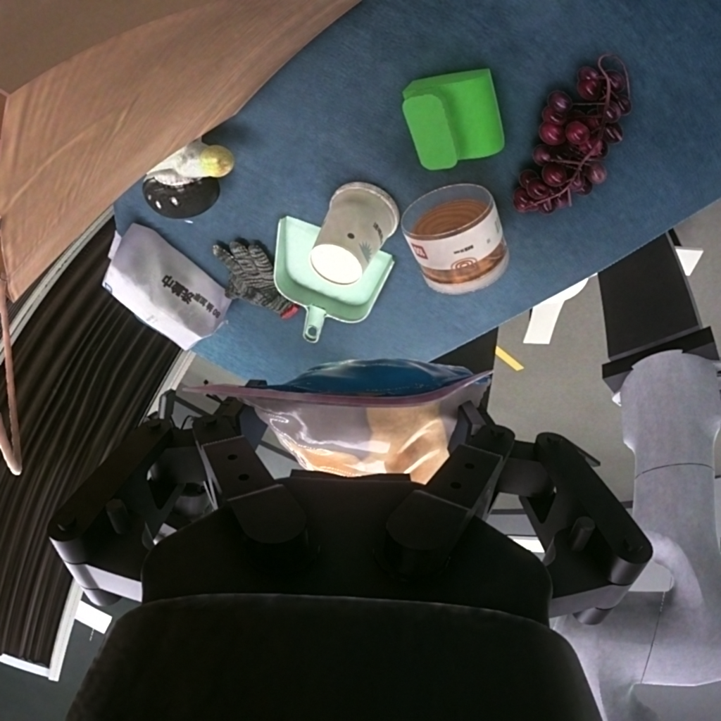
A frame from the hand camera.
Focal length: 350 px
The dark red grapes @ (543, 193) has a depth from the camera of 0.232 m.
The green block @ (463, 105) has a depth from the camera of 0.190 m.
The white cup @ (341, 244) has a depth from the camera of 0.283 m.
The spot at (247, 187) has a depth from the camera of 0.361 m.
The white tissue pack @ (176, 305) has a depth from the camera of 0.492 m.
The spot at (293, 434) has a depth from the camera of 0.110 m.
